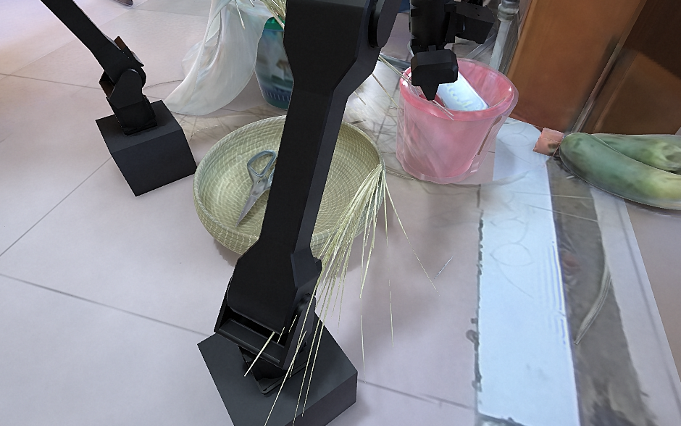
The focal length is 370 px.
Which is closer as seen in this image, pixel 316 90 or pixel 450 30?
pixel 316 90

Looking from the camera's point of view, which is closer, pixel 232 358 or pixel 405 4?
pixel 232 358

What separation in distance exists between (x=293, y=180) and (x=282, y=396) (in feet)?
0.81

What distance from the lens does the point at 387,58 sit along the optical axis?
3.928 ft

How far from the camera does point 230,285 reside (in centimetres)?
35.4

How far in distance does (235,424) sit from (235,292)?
15.4 centimetres

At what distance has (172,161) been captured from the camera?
2.604 ft

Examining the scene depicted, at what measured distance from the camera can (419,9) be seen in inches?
19.54

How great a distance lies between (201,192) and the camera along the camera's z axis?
2.272ft

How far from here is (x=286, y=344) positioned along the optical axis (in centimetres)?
34.5

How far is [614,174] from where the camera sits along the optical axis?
75.1 centimetres

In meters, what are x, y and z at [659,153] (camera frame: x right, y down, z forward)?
(0.638, -0.118, 0.737)

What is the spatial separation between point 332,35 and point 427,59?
25.4 cm

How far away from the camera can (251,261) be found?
1.139ft

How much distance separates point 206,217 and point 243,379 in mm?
280

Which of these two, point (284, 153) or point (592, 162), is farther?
point (592, 162)

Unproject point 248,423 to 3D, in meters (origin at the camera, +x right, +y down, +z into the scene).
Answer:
(-0.097, 0.223, 0.390)
